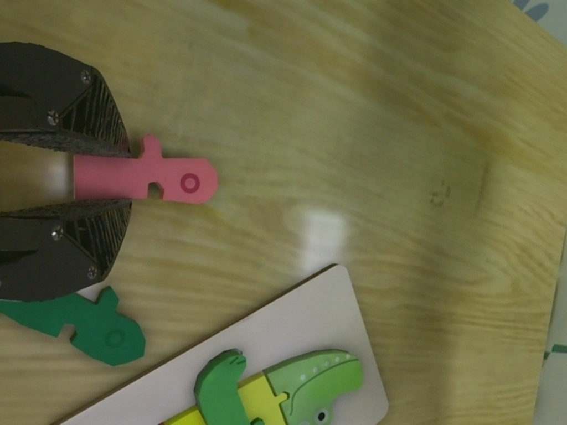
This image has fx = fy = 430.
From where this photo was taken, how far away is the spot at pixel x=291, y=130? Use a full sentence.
Measured from the camera, the spot at pixel x=291, y=130 is 26.9 cm away.

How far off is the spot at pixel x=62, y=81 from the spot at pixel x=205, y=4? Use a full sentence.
Measured in 3D, the distance from the spot at pixel x=205, y=4 to the spot at pixel x=62, y=81 is 13.3 cm.

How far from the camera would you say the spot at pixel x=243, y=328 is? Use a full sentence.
The distance between the lens and the spot at pixel x=243, y=328 is 25.3 cm.

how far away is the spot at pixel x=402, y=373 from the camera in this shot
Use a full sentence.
From the lens, the spot at pixel x=402, y=373 is about 33.4 cm away.

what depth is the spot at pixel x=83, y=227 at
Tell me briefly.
The spot at pixel x=83, y=227 sits 14.4 cm from the camera.

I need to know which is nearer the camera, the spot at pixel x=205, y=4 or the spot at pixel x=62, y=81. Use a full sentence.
The spot at pixel x=205, y=4 and the spot at pixel x=62, y=81 differ in depth, and the closer of them is the spot at pixel x=62, y=81.

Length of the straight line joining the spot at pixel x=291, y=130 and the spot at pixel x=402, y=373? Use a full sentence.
The spot at pixel x=291, y=130 and the spot at pixel x=402, y=373 sit about 21.0 cm from each other.

